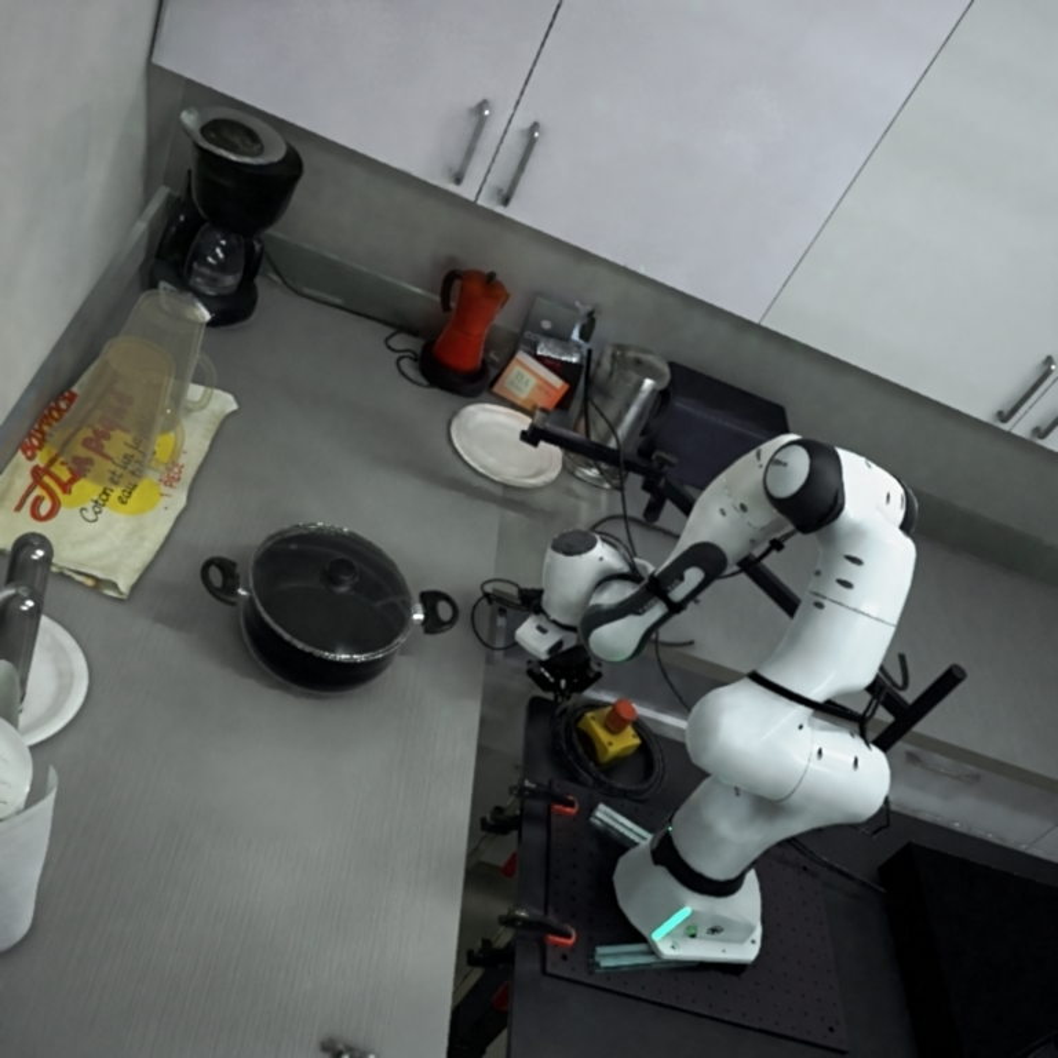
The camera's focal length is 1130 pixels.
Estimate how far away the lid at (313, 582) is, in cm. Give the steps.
Actual size ≈ 24.3 cm
Opposite edges: (253, 552), (407, 629)
Apparent size = √((407 - 253)² + (629 - 552)²) = 172 px
Distance from the camera = focal length · actual size / apparent size = 1130 · 24.3 / 172 = 159.6 cm
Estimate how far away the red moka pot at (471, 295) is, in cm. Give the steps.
Actual size ≈ 20.6 cm
Opposite edges: (464, 374), (478, 270)
Apparent size = √((478 - 464)² + (374 - 270)²) = 105 px
Distance from the camera = focal length · actual size / apparent size = 1130 · 20.6 / 105 = 221.7 cm
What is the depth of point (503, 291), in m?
2.180
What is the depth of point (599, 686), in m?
2.159
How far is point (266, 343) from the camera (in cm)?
213.5
